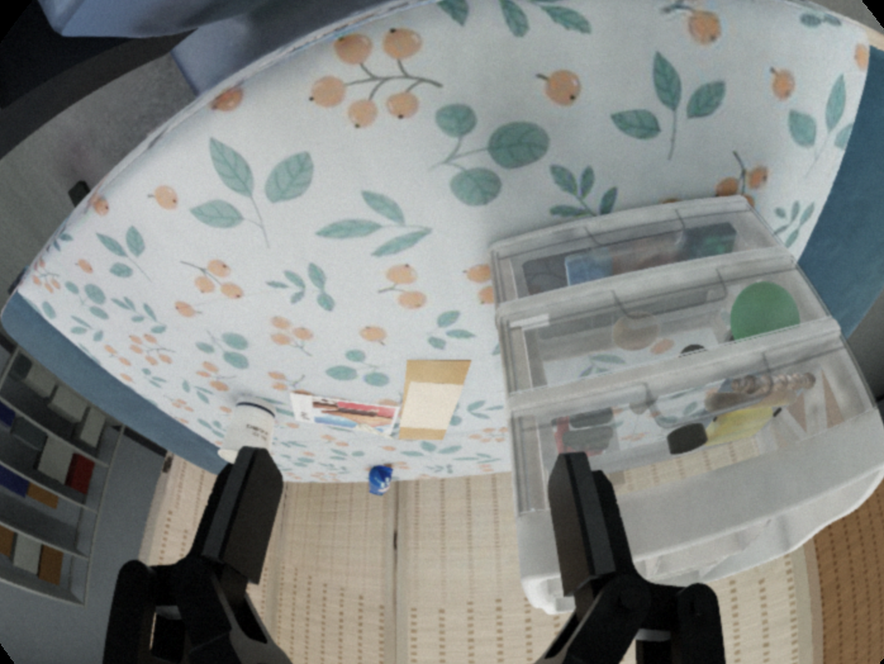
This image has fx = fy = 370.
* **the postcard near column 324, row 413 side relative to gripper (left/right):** left
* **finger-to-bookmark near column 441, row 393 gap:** 12.6 inches
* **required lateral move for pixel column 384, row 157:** left
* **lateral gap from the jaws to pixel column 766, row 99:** right 8.7 inches
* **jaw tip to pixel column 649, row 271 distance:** 6.8 inches
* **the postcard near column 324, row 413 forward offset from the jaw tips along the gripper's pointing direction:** 9.8 inches
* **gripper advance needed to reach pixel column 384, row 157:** 6.5 inches
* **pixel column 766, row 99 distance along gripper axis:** 5.7 inches
